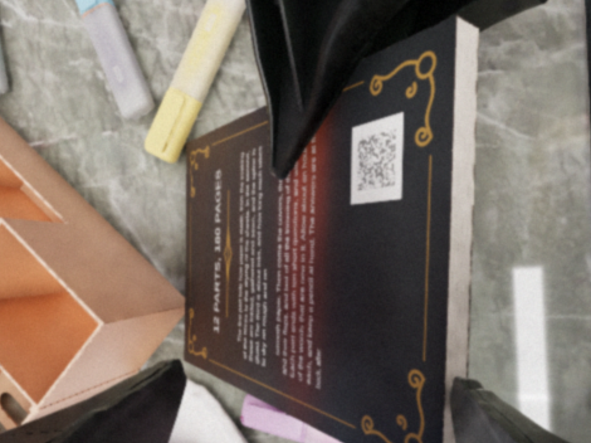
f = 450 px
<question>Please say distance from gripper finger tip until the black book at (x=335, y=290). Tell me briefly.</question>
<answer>51 mm, roughly.</answer>
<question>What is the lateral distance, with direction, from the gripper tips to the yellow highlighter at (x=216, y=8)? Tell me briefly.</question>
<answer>Something like 74 mm to the left.</answer>
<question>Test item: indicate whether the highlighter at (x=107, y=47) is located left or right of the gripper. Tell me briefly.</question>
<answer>Left!</answer>
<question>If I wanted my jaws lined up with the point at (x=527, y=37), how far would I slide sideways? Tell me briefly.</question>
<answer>Probably 112 mm to the right.</answer>
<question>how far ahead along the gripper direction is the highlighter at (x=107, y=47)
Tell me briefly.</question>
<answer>238 mm from the fingertips.</answer>
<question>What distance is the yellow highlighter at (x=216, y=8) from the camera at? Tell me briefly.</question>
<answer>Roughly 285 mm from the viewpoint.</answer>
